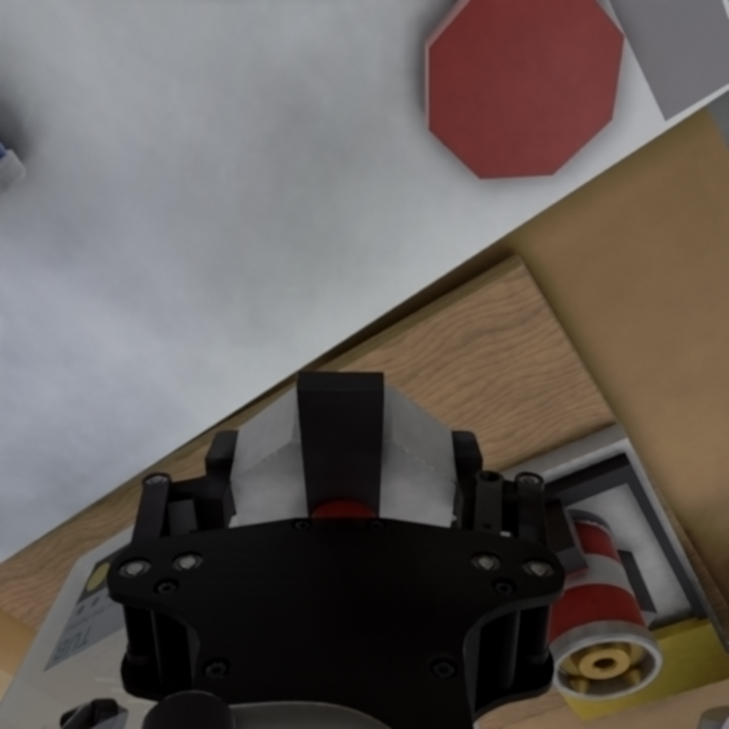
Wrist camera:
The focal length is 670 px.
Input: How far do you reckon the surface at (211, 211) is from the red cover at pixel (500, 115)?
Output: ~110 mm
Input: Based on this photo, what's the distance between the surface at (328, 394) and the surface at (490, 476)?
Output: ~54 mm
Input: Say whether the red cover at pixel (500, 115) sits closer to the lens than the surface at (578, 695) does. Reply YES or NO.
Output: YES
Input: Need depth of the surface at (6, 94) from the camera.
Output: ~228 mm
